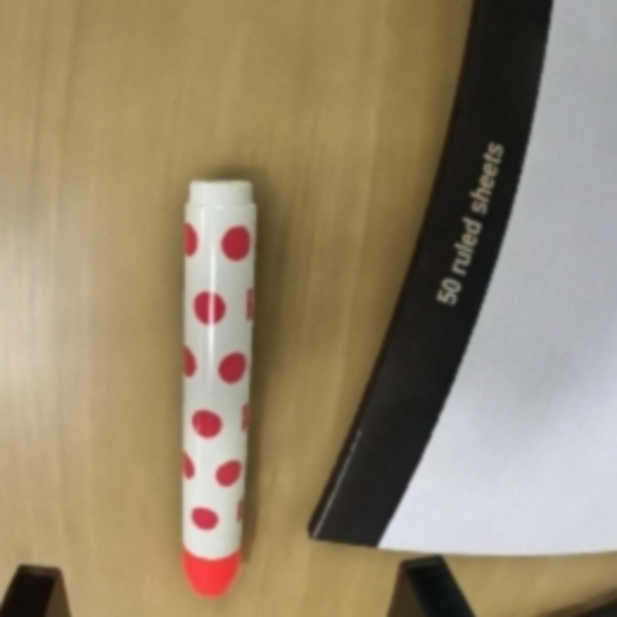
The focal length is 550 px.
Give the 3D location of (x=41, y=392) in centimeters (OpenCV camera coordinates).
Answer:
(-7.4, 2.6, 14.2)

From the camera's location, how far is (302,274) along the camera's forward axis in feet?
0.478

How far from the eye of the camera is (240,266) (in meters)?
0.126

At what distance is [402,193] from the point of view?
0.145 meters

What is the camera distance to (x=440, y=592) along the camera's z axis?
7.8cm

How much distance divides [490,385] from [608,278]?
0.167 feet

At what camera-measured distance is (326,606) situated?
7.20 inches

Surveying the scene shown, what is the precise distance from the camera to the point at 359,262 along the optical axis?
0.148m

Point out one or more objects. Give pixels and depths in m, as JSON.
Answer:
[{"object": "white marker", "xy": [221, 430], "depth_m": 0.135}]

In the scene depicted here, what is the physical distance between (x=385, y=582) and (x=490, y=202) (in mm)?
135

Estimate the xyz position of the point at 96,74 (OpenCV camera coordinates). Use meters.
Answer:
(-0.053, -0.059, 0.121)

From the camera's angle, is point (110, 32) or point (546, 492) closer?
point (110, 32)

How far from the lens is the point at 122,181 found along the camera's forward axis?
130 mm

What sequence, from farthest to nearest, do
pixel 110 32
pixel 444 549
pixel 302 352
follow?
pixel 444 549 > pixel 302 352 > pixel 110 32

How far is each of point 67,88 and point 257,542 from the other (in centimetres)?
14.8

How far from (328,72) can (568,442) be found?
0.142 meters

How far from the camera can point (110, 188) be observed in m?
0.130

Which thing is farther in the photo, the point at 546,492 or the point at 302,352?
the point at 546,492
